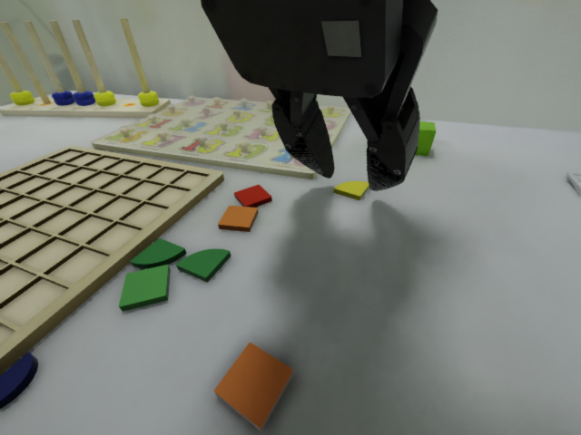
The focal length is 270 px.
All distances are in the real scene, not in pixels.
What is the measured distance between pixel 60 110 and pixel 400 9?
0.58 metres

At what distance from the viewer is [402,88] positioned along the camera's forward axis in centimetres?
12.5

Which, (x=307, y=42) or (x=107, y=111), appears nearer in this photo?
(x=307, y=42)

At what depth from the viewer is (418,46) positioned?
10.5cm

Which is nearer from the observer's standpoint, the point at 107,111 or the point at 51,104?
the point at 107,111

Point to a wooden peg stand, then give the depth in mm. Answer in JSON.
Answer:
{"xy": [132, 108], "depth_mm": 458}

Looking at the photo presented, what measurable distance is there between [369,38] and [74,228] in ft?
0.81

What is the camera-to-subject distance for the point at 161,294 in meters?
0.16

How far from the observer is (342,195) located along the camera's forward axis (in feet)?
0.82

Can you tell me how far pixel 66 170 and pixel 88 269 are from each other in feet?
0.59

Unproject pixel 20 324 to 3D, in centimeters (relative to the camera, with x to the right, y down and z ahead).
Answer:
(-15.2, 6.0, 15.0)

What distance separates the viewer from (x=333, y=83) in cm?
11.8

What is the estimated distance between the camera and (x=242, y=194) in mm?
248

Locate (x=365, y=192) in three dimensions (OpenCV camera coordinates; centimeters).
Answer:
(7.0, -2.3, 25.2)

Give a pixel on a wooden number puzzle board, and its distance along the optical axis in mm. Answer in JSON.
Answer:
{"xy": [214, 137], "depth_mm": 327}

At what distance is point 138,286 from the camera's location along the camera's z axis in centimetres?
16.8

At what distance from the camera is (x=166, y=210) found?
22.6cm

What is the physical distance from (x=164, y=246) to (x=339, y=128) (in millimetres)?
275

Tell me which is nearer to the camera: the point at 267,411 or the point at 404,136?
the point at 267,411
